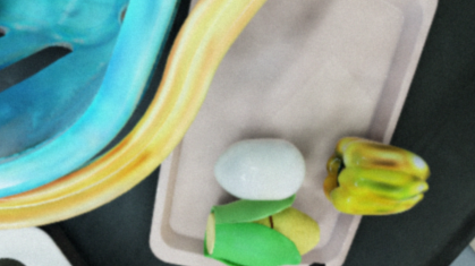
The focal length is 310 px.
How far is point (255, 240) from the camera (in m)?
0.188
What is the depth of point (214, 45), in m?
0.068
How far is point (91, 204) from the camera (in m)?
0.074
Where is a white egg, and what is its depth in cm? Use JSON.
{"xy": [276, 157], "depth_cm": 18.0}
